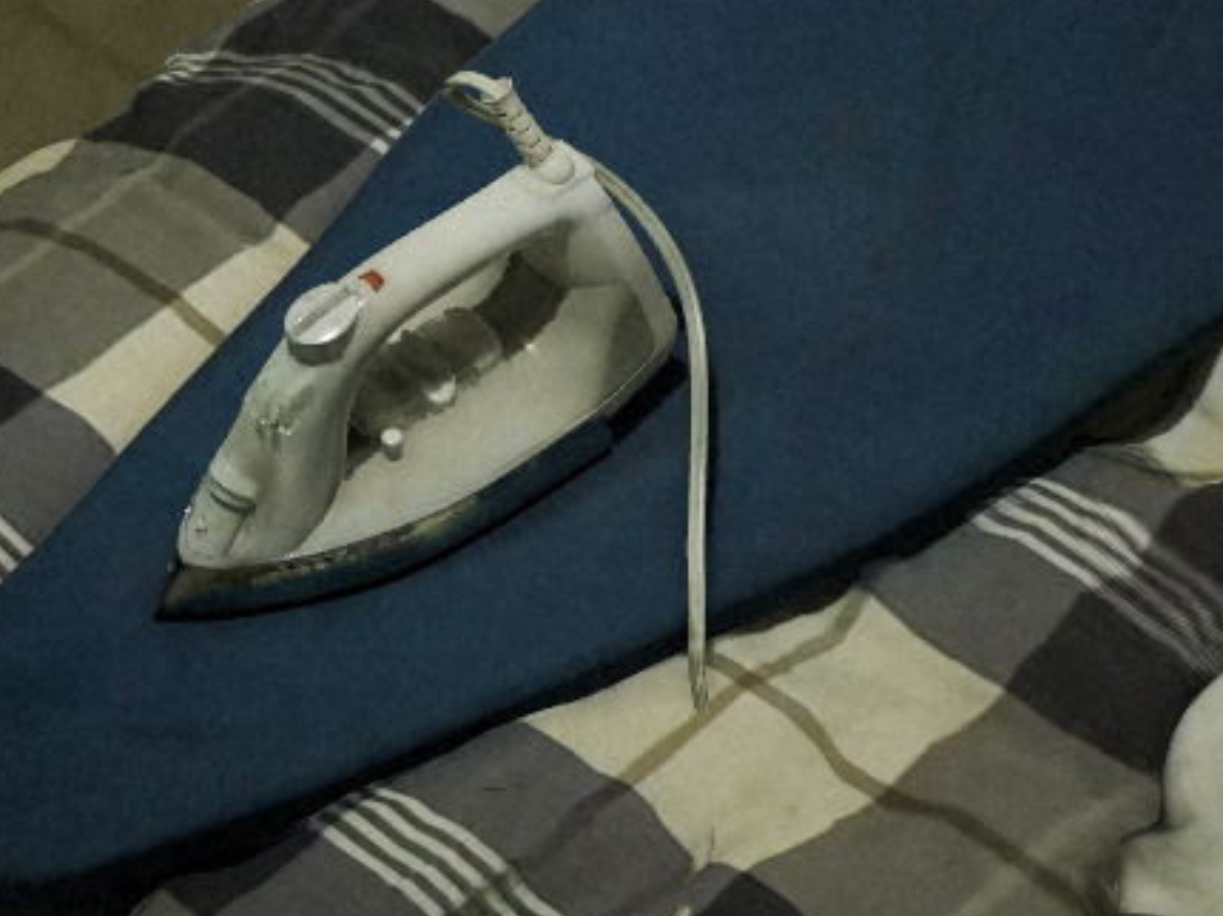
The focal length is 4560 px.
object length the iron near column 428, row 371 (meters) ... 0.24
